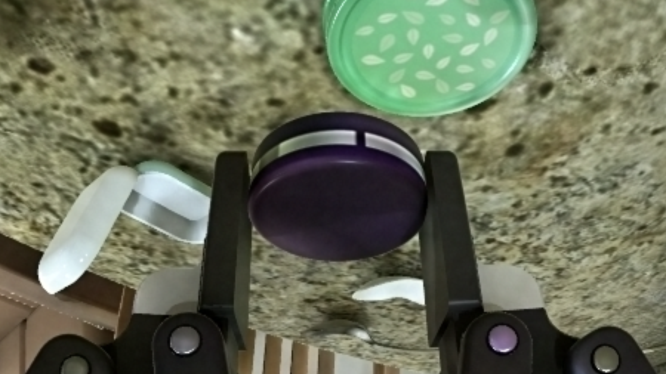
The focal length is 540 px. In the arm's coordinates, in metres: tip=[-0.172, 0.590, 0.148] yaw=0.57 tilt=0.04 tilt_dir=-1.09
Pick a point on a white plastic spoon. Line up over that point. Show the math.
White plastic spoon: at (416, 293)
Going straight down, the gripper lands at: (333, 21)
Offset right in the picture ≈ 0.058 m
Offset up in the picture ≈ -0.217 m
Picture right, in the arm's axes = (cos(yaw), sin(yaw)) = (cos(0.57), sin(0.57)) = (0.842, 0.540)
Picture up, in the arm's axes = (-sin(yaw), cos(yaw)) = (-0.540, 0.842)
Move = offset right × picture right + offset up × picture up = 0.058 × (0.842, 0.540) + (-0.217) × (-0.540, 0.842) = (0.166, -0.151) m
New position = tip + move = (-0.172, 0.590) + (0.166, -0.151) = (-0.006, 0.439) m
Distance to move = √(0.166² + (-0.151)²) = 0.224 m
Lined up before the move (within 0.02 m)? 0.224 ≥ 0.02, so no
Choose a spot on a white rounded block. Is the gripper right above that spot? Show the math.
White rounded block: at (139, 187)
Going straight down, the gripper lands at: (333, 21)
Offset right in the picture ≈ -0.089 m
Offset up in the picture ≈ -0.104 m
Picture right, in the arm's axes = (cos(yaw), sin(yaw)) = (cos(0.57), sin(0.57)) = (0.842, 0.540)
Picture up, in the arm's axes = (-sin(yaw), cos(yaw)) = (-0.540, 0.842)
Move = offset right × picture right + offset up × picture up = -0.089 × (0.842, 0.540) + (-0.104) × (-0.540, 0.842) = (-0.019, -0.136) m
New position = tip + move = (-0.172, 0.590) + (-0.019, -0.136) = (-0.191, 0.454) m
Distance to move = √((-0.019)² + (-0.136)²) = 0.137 m
Lined up (within 0.02 m)? 0.137 ≥ 0.02, so no
